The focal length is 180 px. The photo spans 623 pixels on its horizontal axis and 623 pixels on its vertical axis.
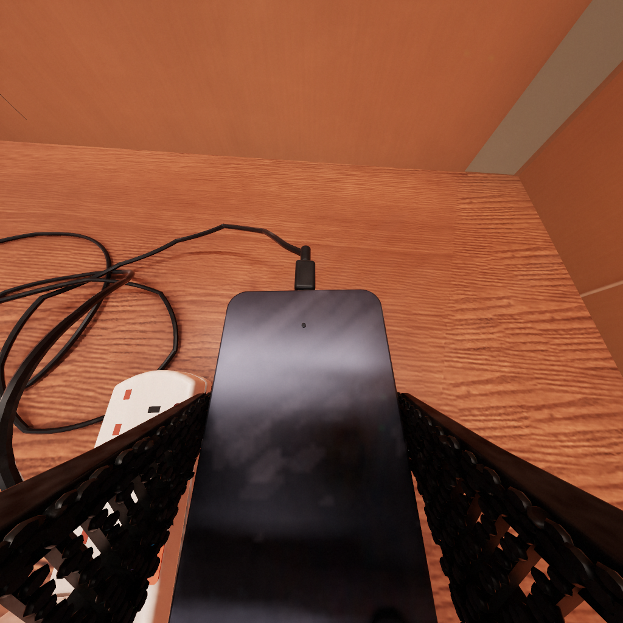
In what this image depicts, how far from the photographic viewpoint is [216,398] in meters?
0.074

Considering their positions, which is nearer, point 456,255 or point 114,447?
point 114,447

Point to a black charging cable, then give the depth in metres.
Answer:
(16, 389), 0.072 metres

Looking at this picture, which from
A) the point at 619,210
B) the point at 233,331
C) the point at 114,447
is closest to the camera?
the point at 114,447

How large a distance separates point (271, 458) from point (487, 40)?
1.291 ft

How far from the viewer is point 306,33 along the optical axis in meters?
0.191

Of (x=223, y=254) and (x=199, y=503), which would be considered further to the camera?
(x=223, y=254)

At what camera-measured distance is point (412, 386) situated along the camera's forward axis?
0.168m

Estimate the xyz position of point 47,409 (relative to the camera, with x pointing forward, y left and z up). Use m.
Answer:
(0.158, 0.227, -0.084)

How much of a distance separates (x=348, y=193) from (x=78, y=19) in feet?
1.119

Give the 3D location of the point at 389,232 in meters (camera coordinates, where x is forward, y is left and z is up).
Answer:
(0.240, -0.101, 0.103)

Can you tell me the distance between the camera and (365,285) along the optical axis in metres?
0.209

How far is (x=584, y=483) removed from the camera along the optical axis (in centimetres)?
14.2

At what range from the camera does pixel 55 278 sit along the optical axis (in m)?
0.205

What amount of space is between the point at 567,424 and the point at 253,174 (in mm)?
454

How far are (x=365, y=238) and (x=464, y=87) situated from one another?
0.650ft

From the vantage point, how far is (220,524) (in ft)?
0.196

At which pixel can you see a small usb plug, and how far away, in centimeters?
[305, 282], 9.6 centimeters

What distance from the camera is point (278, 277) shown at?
21.2 cm
